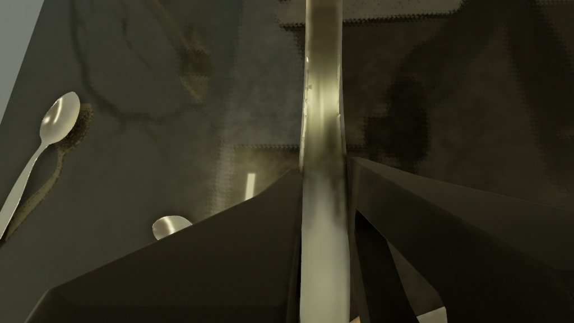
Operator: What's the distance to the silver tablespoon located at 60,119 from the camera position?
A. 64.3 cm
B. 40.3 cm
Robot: B
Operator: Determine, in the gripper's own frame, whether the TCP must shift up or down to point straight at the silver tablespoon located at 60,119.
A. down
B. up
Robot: A
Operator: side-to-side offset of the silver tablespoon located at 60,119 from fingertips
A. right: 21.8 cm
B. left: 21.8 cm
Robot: B
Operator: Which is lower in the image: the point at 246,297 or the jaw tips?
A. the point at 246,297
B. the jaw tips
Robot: A
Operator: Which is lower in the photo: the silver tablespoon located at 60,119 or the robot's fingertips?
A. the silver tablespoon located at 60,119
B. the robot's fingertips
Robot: B
